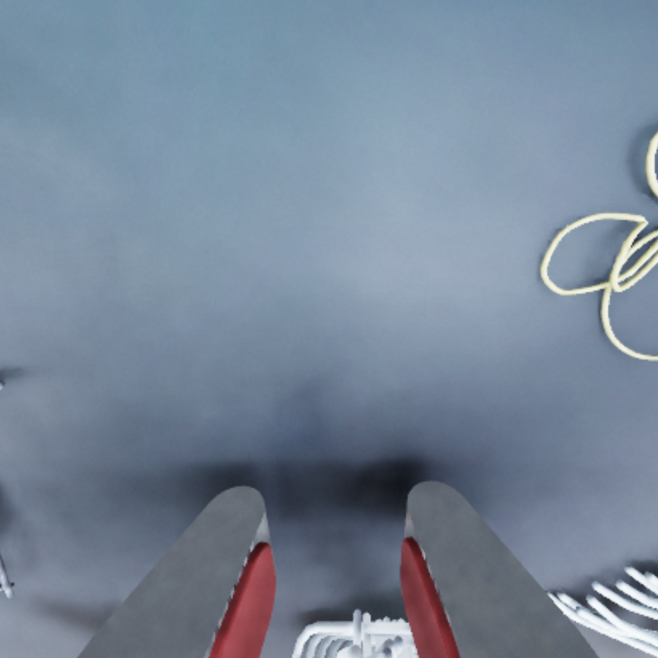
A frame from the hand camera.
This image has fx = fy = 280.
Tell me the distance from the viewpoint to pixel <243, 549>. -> around 8.1 cm
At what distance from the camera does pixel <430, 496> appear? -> around 9.0 cm
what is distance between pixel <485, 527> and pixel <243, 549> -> around 6.8 cm
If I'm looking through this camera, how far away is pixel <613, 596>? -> around 12.6 cm
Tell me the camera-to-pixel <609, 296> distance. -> around 7.6 cm
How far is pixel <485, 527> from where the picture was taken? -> around 8.1 cm
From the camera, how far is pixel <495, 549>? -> around 7.6 cm
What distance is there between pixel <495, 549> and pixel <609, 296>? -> around 7.8 cm
